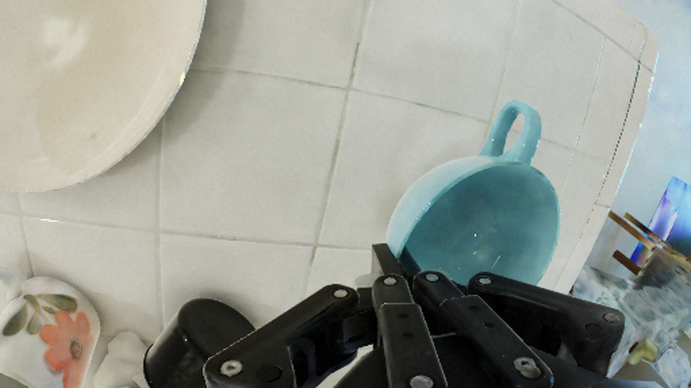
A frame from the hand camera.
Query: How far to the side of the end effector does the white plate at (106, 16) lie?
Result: left 15.0 centimetres
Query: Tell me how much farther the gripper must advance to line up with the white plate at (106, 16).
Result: 3.1 centimetres
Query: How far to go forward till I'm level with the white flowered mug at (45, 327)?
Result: 1.1 centimetres
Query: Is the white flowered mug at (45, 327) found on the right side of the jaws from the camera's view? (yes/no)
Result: no
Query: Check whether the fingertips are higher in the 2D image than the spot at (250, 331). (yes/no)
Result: yes
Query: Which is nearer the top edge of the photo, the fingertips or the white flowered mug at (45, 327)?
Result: the fingertips
